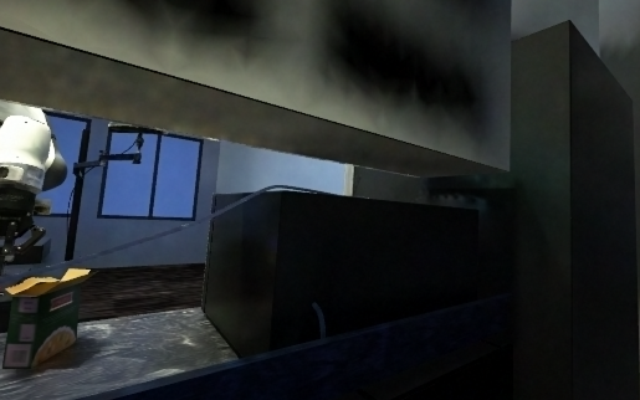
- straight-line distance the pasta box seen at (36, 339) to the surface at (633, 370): 185.7 cm.
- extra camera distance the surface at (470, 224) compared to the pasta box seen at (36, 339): 25.1 cm.
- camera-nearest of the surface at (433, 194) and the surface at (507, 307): The surface at (507, 307).
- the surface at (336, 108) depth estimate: 51.1 cm.
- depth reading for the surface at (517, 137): 89.6 cm.
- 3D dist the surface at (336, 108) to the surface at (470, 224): 58.0 cm.
